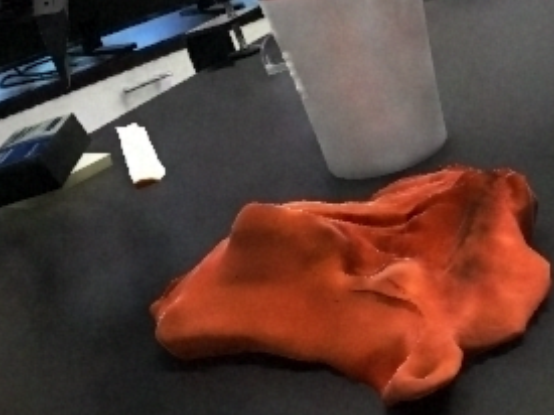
- Is the orange crumpled cloth @ (381, 325) nearer to the camera than the long white strip @ (137, 152), or the other way round? Reply in plain English.
- Looking at the long white strip @ (137, 152) and the orange crumpled cloth @ (381, 325), what sits nearer the lens is the orange crumpled cloth.
- What distance separates the white mug @ (333, 45) from the camera? Roughly is fine. Reply in plain English.
- Measured from the camera, the white mug @ (333, 45) is 0.43 m away.
- Compared to pixel (508, 164), how much farther from the lens is pixel (494, 95)? Roughly is fine. Reply in plain English.
- With pixel (508, 164) set to zero depth, pixel (494, 95) sits at 0.11 m.
- what is distance of pixel (508, 123) to the camera
Roughly is fine. Reply in plain English.
- Pixel (508, 123) appears at a camera distance of 0.47 m.
